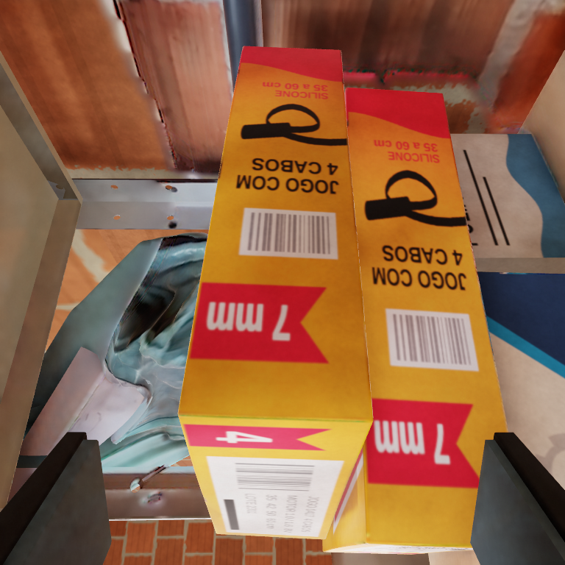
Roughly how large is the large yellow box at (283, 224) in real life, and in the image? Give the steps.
Physical span ~ 24.0 cm
Edge pixels: (270, 536), (291, 47)
Span in pixels = sqrt((291 - 270)**2 + (536 - 47)**2) = 489 px
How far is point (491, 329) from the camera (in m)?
0.215
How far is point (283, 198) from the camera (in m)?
0.187
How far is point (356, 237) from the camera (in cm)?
17.5
